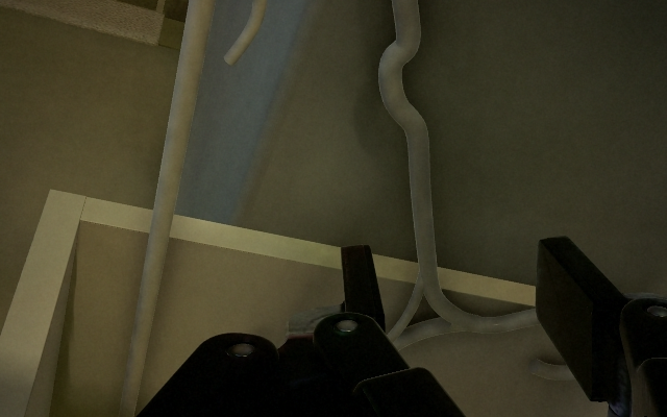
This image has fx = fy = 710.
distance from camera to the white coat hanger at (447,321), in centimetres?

The camera sees the white coat hanger at (447,321) at a depth of 31.3 cm.

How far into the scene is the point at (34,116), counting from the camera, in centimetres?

Seen from the camera, the point at (34,116) lies at a depth of 86.8 cm.

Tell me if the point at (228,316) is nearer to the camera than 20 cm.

No

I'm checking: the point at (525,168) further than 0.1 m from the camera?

Yes

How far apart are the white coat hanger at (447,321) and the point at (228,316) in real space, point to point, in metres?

distance from the white coat hanger at (447,321) to the point at (228,316) is roughly 0.096 m

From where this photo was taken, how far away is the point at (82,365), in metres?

The point at (82,365) is at a depth of 0.328 m.

